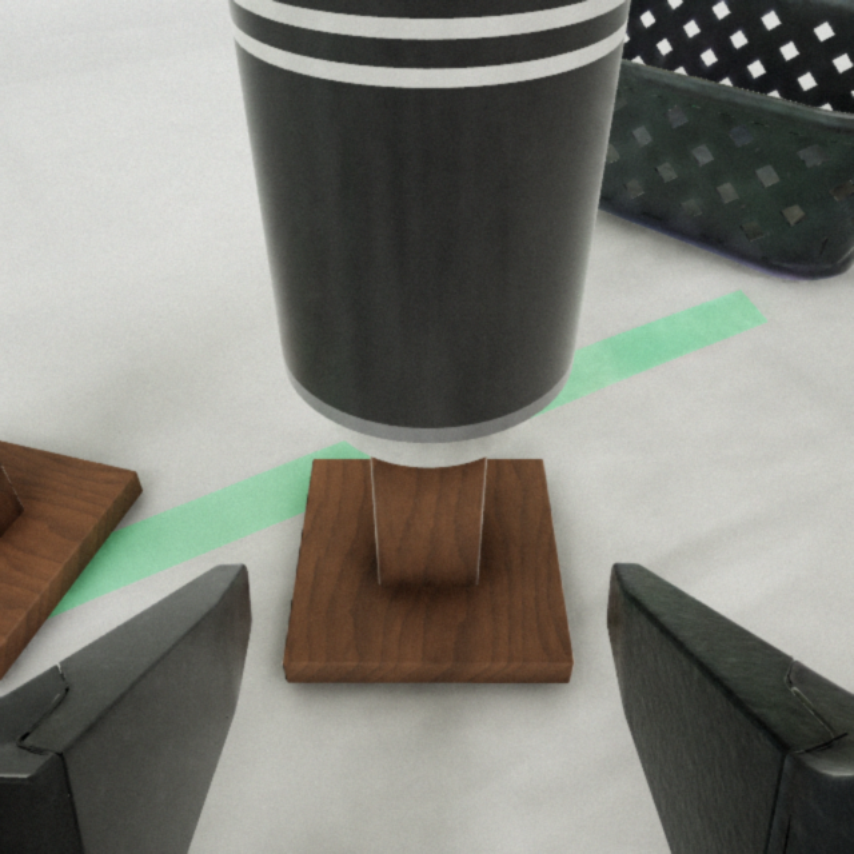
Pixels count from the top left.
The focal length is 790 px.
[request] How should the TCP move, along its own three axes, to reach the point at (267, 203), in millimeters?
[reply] The fingertips will meet the point at (267, 203) after a gripper-frame move of 23 mm to the left, 58 mm up and 9 mm forward.
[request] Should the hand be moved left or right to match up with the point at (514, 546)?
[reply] Relative to the end effector, the point at (514, 546) falls on the right.
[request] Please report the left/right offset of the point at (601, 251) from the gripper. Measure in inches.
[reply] For the fingers to line up with the point at (601, 251), the hand should shift 2.6 in to the right.
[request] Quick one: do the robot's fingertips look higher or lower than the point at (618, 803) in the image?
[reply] In the image, the robot's fingertips appear higher than the point at (618, 803).
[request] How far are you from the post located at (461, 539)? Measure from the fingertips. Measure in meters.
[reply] Measured at the fingertips, my distance to the post located at (461, 539) is 0.043 m.
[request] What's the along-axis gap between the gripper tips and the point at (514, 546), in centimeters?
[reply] The approach depth from the fingertips to the point at (514, 546) is about 5.8 cm.
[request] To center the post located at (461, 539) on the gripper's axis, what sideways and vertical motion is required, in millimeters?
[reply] The alignment correction needed for the post located at (461, 539) in the tool frame is 7 mm to the right and 12 mm down.
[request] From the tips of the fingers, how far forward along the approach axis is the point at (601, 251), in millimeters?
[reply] To be level with the point at (601, 251), the gripper must still advance 197 mm.
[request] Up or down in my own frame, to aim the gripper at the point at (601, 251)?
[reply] For pointing at the point at (601, 251), the required vertical shift in gripper coordinates is up.
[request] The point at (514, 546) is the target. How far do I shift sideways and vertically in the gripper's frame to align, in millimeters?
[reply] The in-plane displacement from the gripper axis to the point at (514, 546) amounts to 20 mm to the right and 22 mm down.
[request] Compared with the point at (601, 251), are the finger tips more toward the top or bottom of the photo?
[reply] The finger tips are nearer the bottom of the photo than the point at (601, 251).
